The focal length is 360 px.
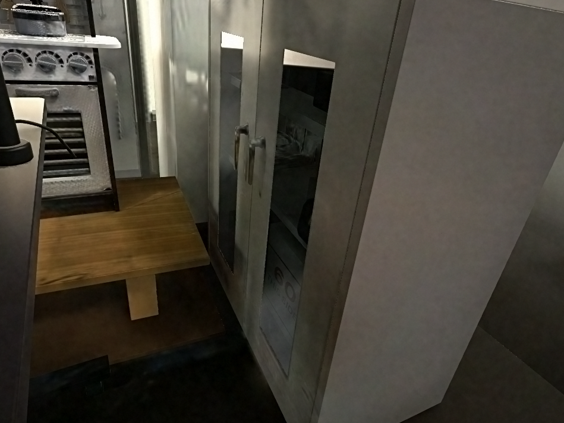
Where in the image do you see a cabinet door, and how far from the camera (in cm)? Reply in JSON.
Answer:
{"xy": [238, 26], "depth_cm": 93.0}

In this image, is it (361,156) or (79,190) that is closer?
(361,156)

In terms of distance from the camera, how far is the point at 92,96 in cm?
104.5

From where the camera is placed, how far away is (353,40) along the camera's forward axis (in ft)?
1.738

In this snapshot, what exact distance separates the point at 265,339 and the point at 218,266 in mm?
471

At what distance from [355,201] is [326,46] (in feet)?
0.846

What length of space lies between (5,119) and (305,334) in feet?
2.135

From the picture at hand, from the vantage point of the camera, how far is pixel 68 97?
102.2 cm

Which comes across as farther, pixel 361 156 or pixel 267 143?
pixel 267 143

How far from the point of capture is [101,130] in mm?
1097

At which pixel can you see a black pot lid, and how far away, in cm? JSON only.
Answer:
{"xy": [37, 6], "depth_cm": 96.9}

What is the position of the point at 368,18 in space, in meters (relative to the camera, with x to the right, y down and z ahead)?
(0.119, -0.265, 0.496)

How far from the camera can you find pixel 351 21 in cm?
52.8

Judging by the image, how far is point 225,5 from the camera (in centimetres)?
99.8

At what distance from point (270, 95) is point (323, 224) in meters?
0.329

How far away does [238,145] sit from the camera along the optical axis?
965 millimetres

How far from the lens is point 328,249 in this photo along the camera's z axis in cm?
66.9

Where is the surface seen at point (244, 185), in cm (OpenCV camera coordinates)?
(-10.7, -7.4, 104.3)

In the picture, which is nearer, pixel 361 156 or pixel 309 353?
pixel 361 156
